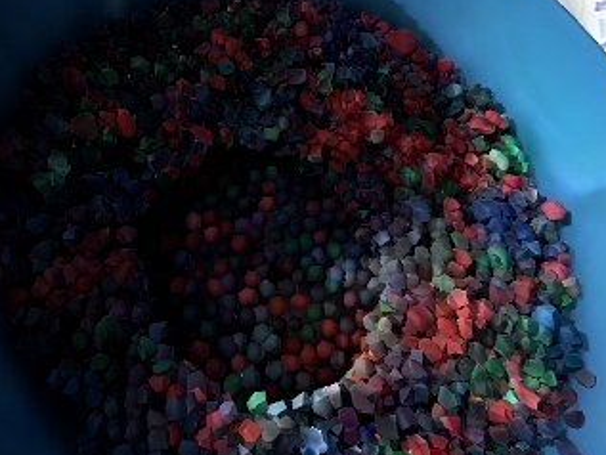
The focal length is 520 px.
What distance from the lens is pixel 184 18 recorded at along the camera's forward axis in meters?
0.133

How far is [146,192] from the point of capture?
11.6cm

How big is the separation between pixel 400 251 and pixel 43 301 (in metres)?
0.084

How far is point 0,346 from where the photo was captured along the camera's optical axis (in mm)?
91

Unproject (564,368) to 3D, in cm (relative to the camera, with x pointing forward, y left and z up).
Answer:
(14.1, -6.1, -3.2)

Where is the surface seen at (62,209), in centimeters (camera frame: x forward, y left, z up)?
(10.6, 5.2, 0.4)

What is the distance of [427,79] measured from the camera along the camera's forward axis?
161 millimetres

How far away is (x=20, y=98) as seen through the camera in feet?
0.342

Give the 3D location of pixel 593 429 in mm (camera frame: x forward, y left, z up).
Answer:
(134, -63, -43)

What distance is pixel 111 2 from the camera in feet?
0.399

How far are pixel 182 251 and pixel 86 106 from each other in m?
0.043

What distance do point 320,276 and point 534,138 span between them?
77 mm

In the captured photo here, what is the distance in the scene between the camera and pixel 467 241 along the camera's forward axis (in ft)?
0.485

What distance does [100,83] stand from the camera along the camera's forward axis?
4.61 inches

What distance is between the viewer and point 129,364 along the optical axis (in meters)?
0.104
